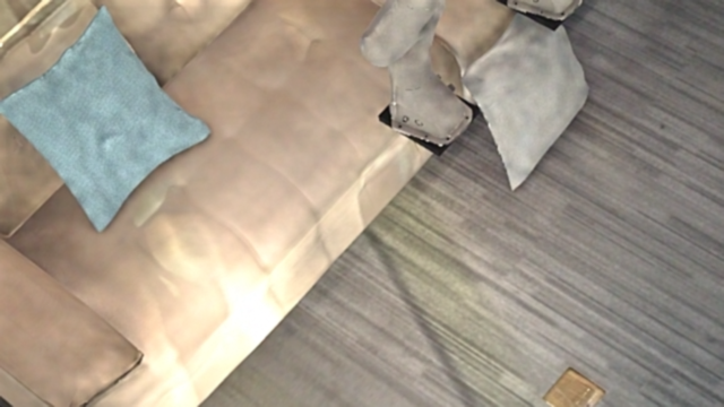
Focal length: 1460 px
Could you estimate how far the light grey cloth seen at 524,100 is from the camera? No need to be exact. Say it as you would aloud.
Four hundred two centimetres
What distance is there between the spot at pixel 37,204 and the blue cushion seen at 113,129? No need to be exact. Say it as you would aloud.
Thirty-two centimetres
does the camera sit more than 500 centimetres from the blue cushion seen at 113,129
Nope
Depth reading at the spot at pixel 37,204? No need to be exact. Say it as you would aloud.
Three hundred eighty-eight centimetres
